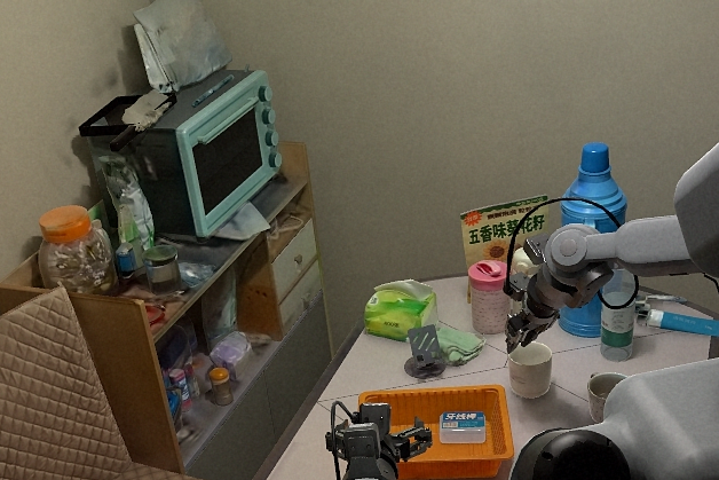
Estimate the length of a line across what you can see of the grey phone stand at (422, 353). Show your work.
True size ≈ 10.2 cm
Edge pixels: (417, 327), (427, 379)
Size in pixels = √((427 − 417)² + (379 − 327)²) = 53 px
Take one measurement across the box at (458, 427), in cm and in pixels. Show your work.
True size ≈ 7.9 cm
Edge pixels: (439, 427), (485, 427)
Size in pixels = 485 − 439 = 46 px
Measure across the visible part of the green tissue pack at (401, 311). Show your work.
True size ≈ 15.3 cm
Edge pixels: (364, 311), (437, 311)
Size in pixels = 437 − 364 = 73 px
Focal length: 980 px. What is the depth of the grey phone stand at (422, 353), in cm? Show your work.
Distance from the camera = focal length × true size / size in pixels = 980 × 10.2 / 53 = 188.6 cm
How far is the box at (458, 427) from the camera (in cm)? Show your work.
Distance from the camera = focal length × true size / size in pixels = 980 × 7.9 / 46 = 168.3 cm
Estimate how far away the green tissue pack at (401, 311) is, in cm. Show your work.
Distance from the camera = focal length × true size / size in pixels = 980 × 15.3 / 73 = 205.4 cm
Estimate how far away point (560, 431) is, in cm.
100.9
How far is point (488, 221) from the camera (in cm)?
201.1
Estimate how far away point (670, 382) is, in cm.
102.2
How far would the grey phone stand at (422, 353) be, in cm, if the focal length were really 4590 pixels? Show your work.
Distance from the camera = focal length × true size / size in pixels = 4590 × 10.2 / 53 = 883.4 cm
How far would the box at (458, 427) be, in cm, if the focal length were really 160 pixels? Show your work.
Distance from the camera = focal length × true size / size in pixels = 160 × 7.9 / 46 = 27.5 cm
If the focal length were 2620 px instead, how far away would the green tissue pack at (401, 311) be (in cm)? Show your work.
Distance from the camera = focal length × true size / size in pixels = 2620 × 15.3 / 73 = 549.1 cm
